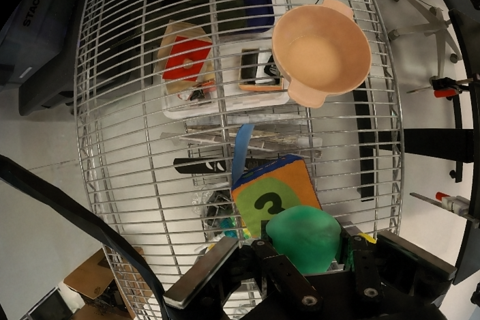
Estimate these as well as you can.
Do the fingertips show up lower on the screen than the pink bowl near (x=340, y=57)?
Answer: yes
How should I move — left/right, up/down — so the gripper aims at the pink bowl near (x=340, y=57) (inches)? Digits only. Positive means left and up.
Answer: [-3.0, +7.6]
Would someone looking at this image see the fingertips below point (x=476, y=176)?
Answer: yes
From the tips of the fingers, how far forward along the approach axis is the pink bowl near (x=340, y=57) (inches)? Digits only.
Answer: 4.2
